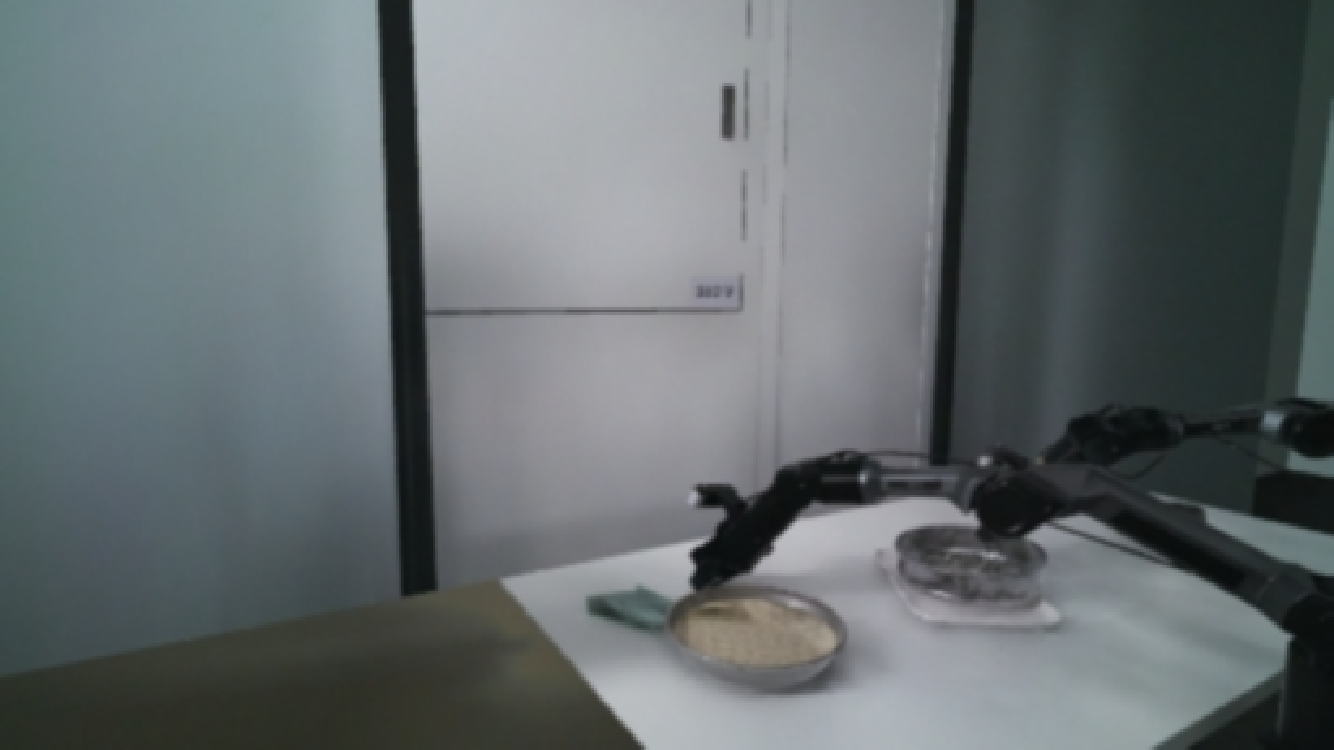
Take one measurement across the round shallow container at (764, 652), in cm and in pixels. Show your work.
True size: about 20.8 cm
Edge pixels: (670, 636), (846, 636)
Size in the image = 846 - 670 = 176 px
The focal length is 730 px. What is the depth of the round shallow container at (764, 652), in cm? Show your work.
Depth = focal length * true size / size in the image = 730 * 20.8 / 176 = 86.3 cm
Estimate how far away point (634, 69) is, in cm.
156.3
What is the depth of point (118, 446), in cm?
115.7
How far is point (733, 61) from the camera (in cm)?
169.5
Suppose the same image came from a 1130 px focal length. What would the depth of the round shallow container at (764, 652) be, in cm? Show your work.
Depth = focal length * true size / size in the image = 1130 * 20.8 / 176 = 133.5 cm
